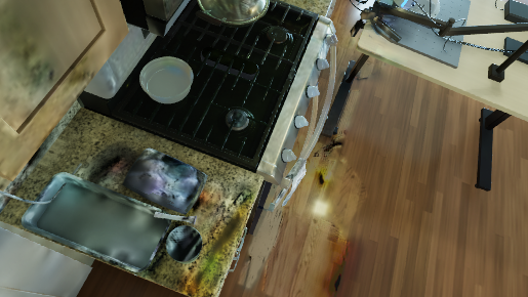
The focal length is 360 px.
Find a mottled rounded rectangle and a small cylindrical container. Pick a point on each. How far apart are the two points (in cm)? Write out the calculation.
Mottled rounded rectangle: pixel (184, 191), depth ≈ 106.3 cm
Small cylindrical container: pixel (178, 249), depth ≈ 90.7 cm
Gap in the image plane ≈ 12.7 cm
Depth gap = 106.3 - 90.7 = 15.6 cm
Distance = sqrt(gap in the image plane^2 + depth gap^2) = sqrt(12.7^2 + 15.6^2) = 20.1 cm
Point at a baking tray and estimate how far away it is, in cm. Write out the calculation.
Location: (107, 230)
Edges: (96, 256), (117, 192)
Apparent span = sqrt((117 - 96)^2 + (256 - 192)^2) = 67 px
Actual span ≈ 17.6 cm
Distance from the camera = focal length * actual span / apparent span = 360 * 17.6 / 67 = 94.6 cm
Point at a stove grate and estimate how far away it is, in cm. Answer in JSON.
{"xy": [197, 142], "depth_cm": 113.7}
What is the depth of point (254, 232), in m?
1.825
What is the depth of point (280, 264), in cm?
189.7
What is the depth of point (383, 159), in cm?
228.9
